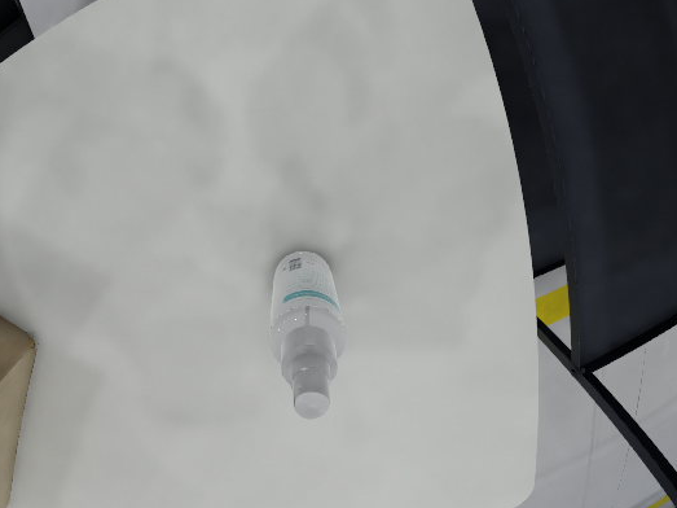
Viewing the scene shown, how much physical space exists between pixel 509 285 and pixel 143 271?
0.273 meters

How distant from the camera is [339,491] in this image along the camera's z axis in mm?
367

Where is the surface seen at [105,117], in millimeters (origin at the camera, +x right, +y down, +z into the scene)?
(-149, -94, 240)

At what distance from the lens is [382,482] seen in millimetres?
369

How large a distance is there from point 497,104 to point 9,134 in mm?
342

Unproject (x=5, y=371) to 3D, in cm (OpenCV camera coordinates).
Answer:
(-24.2, 8.2, 23.4)

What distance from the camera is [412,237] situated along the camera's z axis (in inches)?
11.44

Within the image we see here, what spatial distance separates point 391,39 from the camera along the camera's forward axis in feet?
0.809

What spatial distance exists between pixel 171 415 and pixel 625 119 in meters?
0.676

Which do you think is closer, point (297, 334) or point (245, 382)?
point (297, 334)

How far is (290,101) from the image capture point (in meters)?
0.253

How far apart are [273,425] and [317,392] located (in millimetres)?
199

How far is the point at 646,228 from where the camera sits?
1.847 ft

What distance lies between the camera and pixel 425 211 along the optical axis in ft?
0.937

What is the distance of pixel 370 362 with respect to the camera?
32.0cm

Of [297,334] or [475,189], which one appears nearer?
[297,334]

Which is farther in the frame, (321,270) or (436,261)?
(436,261)
